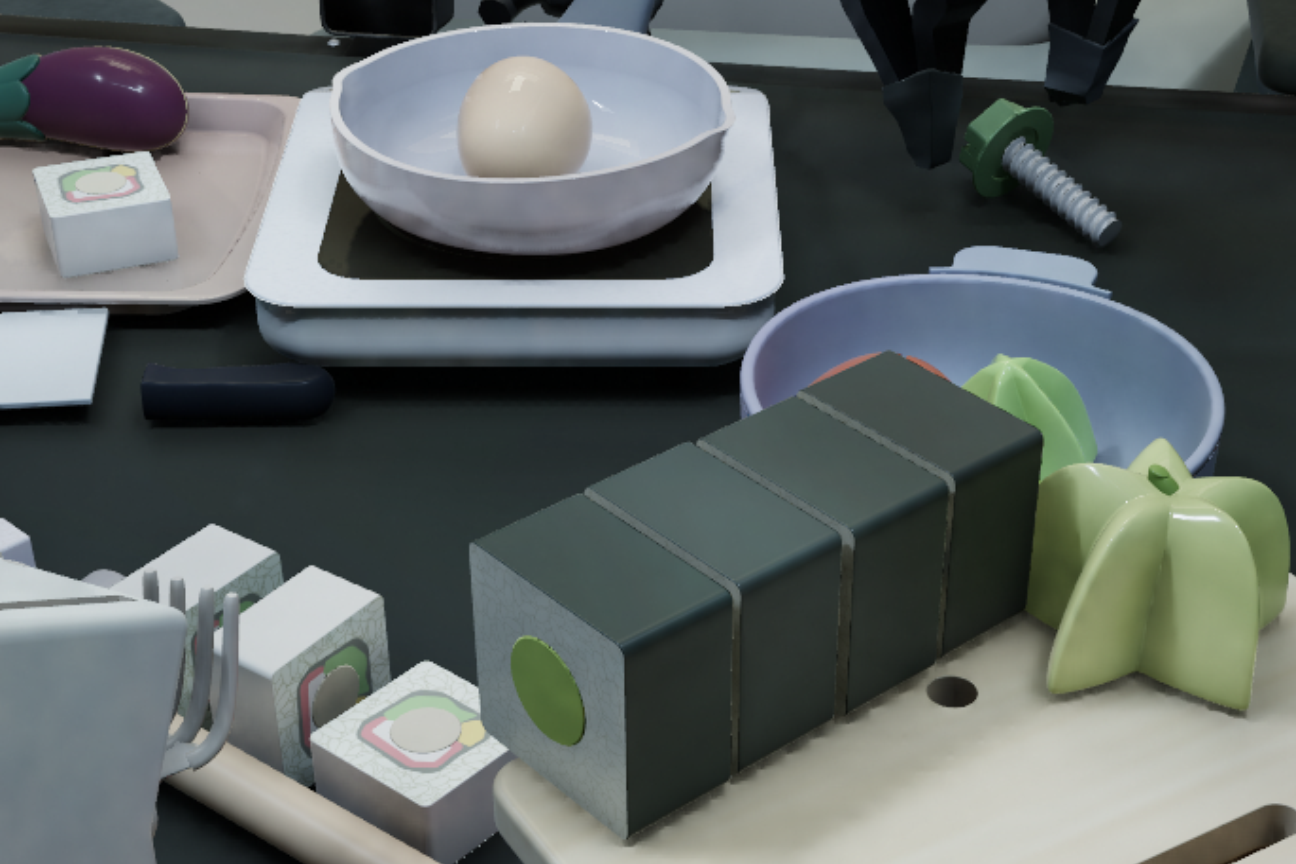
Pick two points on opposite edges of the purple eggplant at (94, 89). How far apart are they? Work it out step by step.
True span ≈ 3.3 cm
Edges: (94, 47), (94, 147)
Span in pixels = 147 - 47 = 100 px
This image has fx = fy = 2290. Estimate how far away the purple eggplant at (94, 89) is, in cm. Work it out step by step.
Depth = focal length * true span / span in pixels = 2290 * 3.3 / 100 = 75.6 cm
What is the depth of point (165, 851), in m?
0.508
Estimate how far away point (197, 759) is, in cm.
41.7
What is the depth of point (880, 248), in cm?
74.5
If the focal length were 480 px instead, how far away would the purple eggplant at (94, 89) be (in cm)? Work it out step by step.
Depth = focal length * true span / span in pixels = 480 * 3.3 / 100 = 15.8 cm
